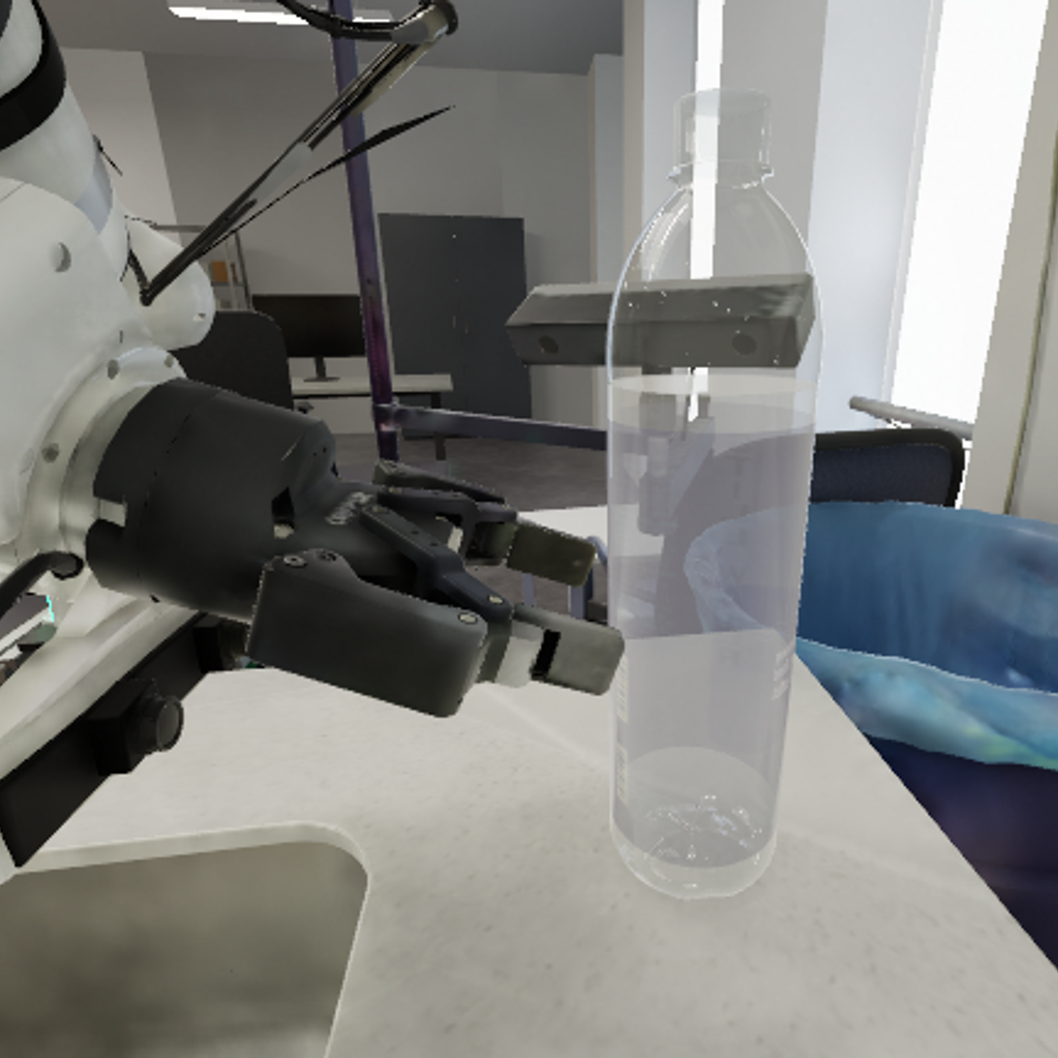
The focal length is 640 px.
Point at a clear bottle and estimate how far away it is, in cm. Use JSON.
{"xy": [743, 468], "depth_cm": 19.4}
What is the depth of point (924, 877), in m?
0.268
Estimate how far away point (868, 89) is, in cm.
160.1
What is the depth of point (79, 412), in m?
0.181
